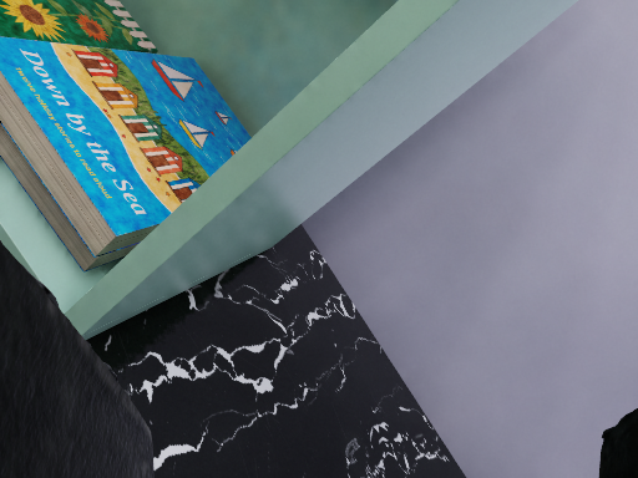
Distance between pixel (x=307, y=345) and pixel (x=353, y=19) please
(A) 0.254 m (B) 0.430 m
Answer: (A) 0.254 m
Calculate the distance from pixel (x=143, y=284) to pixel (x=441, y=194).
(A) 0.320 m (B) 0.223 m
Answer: (A) 0.320 m
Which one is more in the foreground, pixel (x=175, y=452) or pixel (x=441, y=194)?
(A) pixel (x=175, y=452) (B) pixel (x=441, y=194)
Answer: (A) pixel (x=175, y=452)
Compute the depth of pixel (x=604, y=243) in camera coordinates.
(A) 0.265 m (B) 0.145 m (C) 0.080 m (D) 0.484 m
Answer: (D) 0.484 m
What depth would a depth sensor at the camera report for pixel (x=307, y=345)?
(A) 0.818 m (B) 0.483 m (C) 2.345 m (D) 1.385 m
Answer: (B) 0.483 m
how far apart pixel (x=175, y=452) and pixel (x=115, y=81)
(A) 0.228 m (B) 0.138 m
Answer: (A) 0.228 m
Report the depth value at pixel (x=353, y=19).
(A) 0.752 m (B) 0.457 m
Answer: (B) 0.457 m
